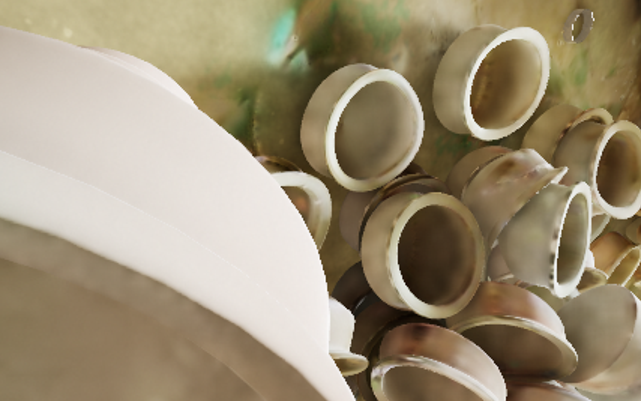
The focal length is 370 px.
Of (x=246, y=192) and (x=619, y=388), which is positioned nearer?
(x=246, y=192)

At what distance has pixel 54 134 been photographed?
0.145 ft

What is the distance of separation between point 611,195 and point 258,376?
27.99 inches

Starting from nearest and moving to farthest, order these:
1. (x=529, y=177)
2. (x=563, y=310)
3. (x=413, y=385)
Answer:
1. (x=529, y=177)
2. (x=413, y=385)
3. (x=563, y=310)

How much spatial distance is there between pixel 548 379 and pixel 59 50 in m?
0.550

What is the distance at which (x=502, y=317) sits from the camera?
41.5 centimetres

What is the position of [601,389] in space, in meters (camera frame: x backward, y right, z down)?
(-0.475, 0.308, 0.209)

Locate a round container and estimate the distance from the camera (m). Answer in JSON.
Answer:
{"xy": [356, 152], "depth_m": 0.456}

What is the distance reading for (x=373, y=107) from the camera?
44.2 centimetres

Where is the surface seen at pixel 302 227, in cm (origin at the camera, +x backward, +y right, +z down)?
(-8.4, -0.5, 0.6)

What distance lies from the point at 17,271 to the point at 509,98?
0.554 m

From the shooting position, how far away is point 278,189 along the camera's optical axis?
0.260ft

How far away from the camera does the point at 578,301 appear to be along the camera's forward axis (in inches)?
20.82

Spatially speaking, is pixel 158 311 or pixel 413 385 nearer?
pixel 158 311

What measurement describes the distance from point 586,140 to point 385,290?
36.4 cm

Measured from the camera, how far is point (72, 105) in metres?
0.049

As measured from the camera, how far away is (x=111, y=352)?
133 millimetres

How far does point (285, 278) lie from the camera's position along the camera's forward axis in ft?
0.222
